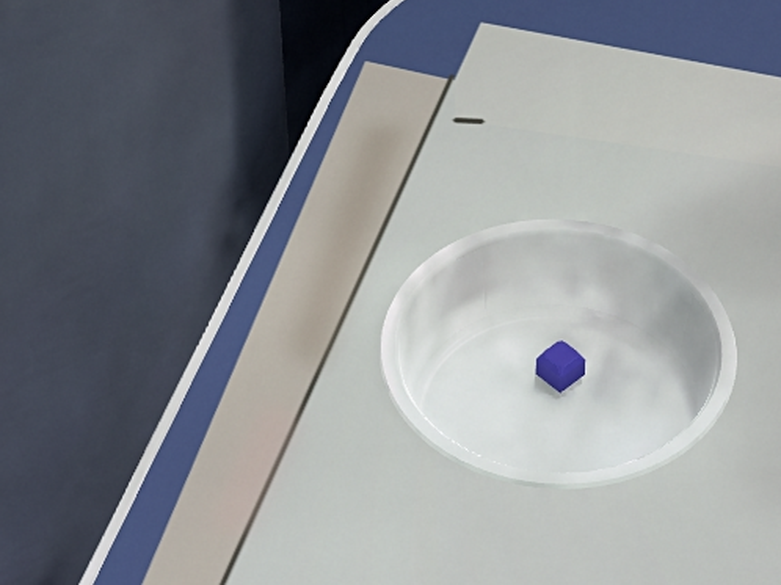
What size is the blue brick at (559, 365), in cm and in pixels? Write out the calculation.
Actual size ≈ 1.0 cm
Edge pixels: (545, 381), (576, 349)
Size in pixels = √((576 − 545)² + (381 − 349)²) = 45 px
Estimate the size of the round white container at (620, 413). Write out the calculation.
Actual size ≈ 8.0 cm
Edge pixels: (379, 354), (736, 354)
Size in pixels = 736 − 379 = 357 px
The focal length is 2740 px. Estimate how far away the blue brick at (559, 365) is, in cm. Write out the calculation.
Distance from the camera = focal length × actual size ÷ size in pixels = 2740 × 1.0 ÷ 45 = 60.9 cm
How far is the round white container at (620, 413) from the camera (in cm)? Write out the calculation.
Distance from the camera = focal length × actual size ÷ size in pixels = 2740 × 8.0 ÷ 357 = 61.4 cm
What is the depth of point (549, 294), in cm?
65.0
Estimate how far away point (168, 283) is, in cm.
72.3
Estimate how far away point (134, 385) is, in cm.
73.7
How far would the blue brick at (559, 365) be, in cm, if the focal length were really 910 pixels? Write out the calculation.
Distance from the camera = focal length × actual size ÷ size in pixels = 910 × 1.0 ÷ 45 = 20.2 cm
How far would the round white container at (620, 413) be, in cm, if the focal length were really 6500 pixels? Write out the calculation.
Distance from the camera = focal length × actual size ÷ size in pixels = 6500 × 8.0 ÷ 357 = 145.7 cm
